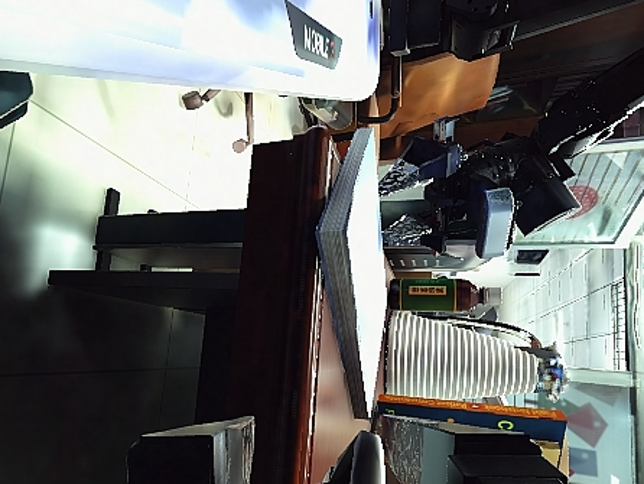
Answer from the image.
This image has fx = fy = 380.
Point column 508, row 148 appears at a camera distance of 43.2 centimeters.
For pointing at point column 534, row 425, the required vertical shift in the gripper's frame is down.
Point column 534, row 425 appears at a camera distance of 45.0 centimeters.
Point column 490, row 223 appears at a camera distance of 36.7 centimeters.
